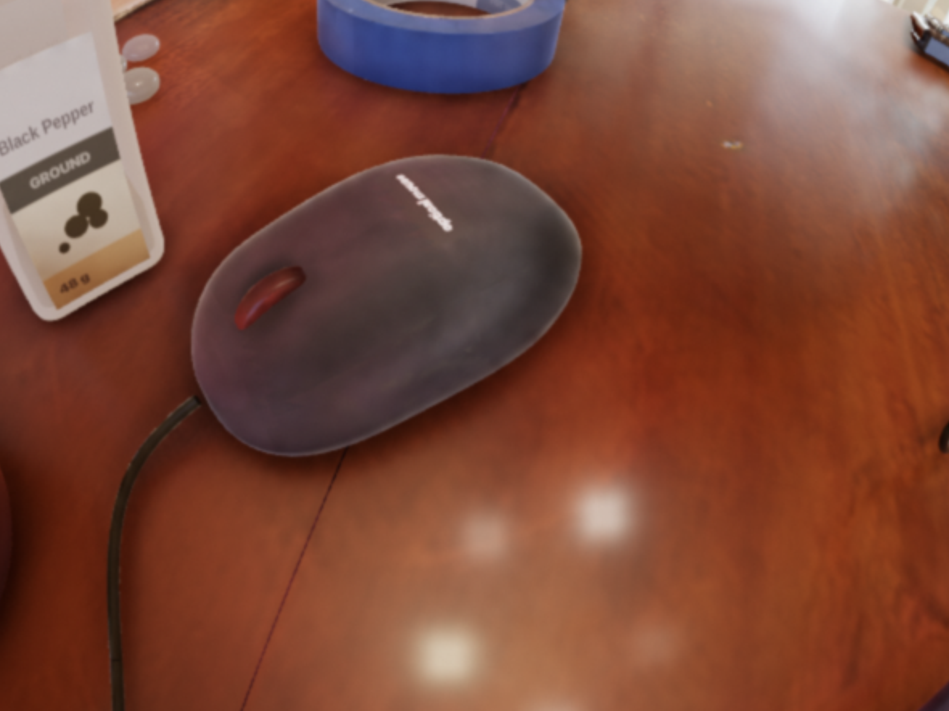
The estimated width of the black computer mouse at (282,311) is 0.06 m.
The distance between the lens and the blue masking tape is 0.24 m.
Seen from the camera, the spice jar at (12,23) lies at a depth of 0.08 m.
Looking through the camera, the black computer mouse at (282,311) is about 0.12 m away.
